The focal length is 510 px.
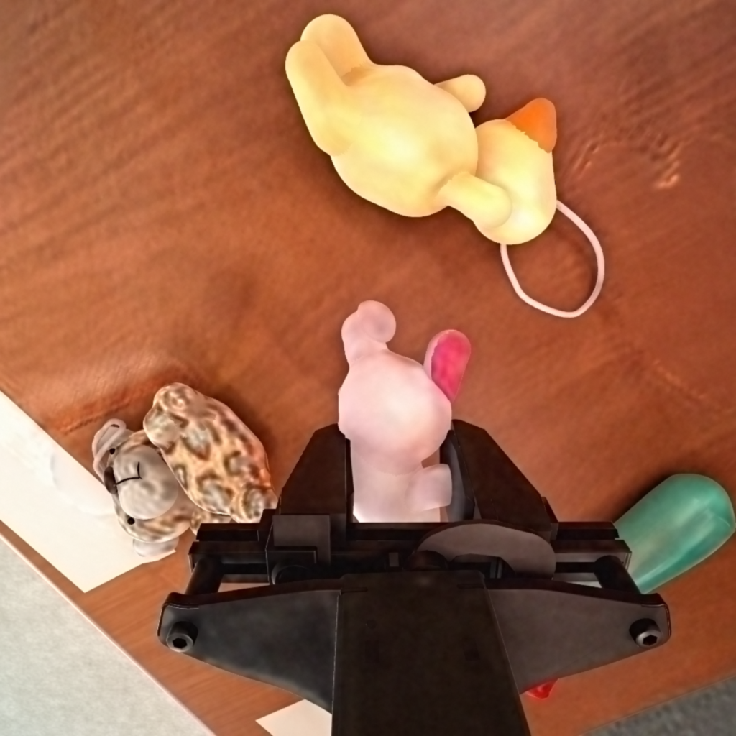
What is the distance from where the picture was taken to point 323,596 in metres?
0.098

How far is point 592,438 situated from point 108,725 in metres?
1.496

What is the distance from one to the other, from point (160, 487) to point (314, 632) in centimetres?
9.5

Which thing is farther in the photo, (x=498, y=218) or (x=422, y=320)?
(x=422, y=320)

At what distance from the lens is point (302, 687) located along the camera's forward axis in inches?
4.22

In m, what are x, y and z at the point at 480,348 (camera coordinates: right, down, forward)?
(0.041, -0.007, 0.186)

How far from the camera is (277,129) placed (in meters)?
0.160

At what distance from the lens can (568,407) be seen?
0.194m

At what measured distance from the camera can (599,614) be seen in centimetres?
10.0

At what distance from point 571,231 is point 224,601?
0.490 ft

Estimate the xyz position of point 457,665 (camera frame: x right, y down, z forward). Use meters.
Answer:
(0.014, 0.047, 0.082)

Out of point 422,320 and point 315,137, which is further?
point 422,320

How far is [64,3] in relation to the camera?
149mm

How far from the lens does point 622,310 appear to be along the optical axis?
0.180m

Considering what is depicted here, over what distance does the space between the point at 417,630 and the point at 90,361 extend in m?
0.156

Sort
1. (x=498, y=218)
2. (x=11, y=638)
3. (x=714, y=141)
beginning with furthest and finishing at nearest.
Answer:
(x=11, y=638) > (x=714, y=141) > (x=498, y=218)

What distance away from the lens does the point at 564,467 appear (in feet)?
0.666
